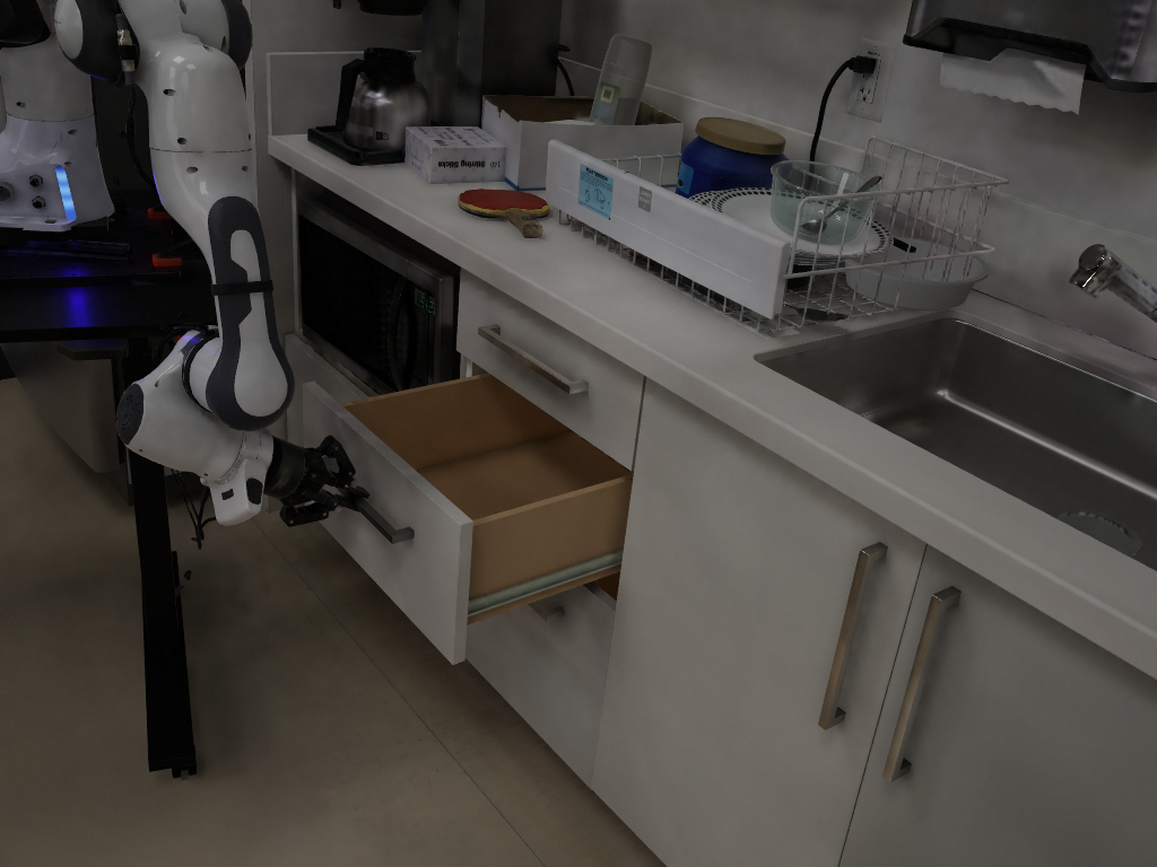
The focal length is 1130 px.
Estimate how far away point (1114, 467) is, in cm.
148.8
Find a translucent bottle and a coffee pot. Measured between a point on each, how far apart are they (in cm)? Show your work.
Translucent bottle: pixel (634, 60), depth ~ 203.4 cm
Coffee pot: pixel (371, 122), depth ~ 206.2 cm
Offset across the image ~ 49.1 cm
Depth offset = 206.2 - 203.4 = 2.8 cm
Straight-line distance = sqrt(offset across the image**2 + depth offset**2) = sqrt(49.1**2 + 2.8**2) = 49.2 cm
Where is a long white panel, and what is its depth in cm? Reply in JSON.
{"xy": [698, 237], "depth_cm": 150.2}
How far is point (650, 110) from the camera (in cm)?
217.1
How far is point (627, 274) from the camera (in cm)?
163.7
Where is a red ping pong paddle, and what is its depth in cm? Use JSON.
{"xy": [518, 209], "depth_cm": 185.2}
